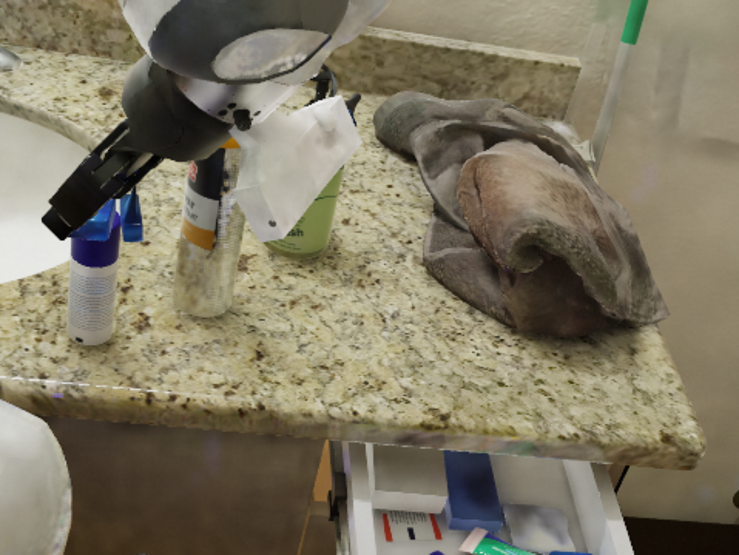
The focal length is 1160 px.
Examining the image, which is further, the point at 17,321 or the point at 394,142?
the point at 394,142

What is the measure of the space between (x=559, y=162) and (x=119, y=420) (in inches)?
20.82

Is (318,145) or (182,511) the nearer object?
(318,145)

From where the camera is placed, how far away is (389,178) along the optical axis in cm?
125.4

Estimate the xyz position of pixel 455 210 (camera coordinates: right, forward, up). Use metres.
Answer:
(0.088, 1.185, 0.068)

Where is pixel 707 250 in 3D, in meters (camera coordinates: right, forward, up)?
(0.469, 1.607, 0.037)

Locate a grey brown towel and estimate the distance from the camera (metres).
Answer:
(551, 211), 1.036 metres

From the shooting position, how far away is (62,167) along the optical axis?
4.142 feet

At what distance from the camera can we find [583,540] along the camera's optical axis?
3.473 feet

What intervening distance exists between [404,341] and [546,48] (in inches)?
20.42

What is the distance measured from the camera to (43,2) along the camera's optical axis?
1.29 metres

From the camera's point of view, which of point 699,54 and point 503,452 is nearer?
point 503,452

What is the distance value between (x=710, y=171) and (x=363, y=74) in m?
0.49

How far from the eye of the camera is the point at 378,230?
46.13 inches

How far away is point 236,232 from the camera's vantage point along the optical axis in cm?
96.6

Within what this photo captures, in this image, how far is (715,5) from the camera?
1.38m

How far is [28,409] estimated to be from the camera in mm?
920

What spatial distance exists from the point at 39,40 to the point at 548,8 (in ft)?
1.92
